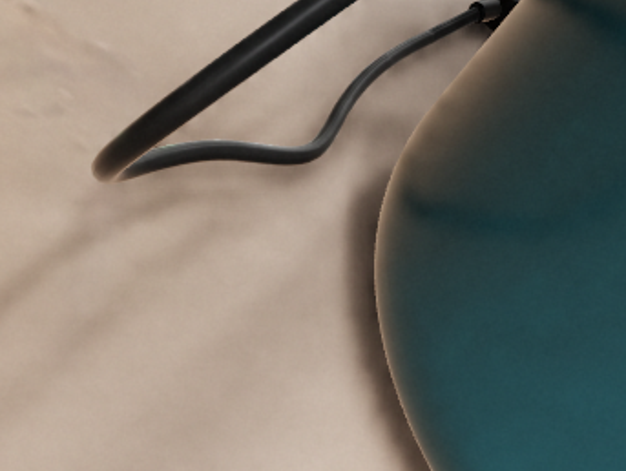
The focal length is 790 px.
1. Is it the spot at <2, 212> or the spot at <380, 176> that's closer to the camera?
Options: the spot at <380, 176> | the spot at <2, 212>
the spot at <2, 212>
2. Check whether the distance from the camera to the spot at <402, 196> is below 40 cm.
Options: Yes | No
Yes
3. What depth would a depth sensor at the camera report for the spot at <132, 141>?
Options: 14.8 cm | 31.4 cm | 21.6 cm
14.8 cm
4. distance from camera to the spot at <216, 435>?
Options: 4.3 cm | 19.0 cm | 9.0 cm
19.0 cm
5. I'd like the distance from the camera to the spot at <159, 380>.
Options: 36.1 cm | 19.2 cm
19.2 cm
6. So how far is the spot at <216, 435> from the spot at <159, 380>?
1.9 cm
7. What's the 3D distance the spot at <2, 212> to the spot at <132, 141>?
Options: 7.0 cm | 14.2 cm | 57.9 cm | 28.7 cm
7.0 cm
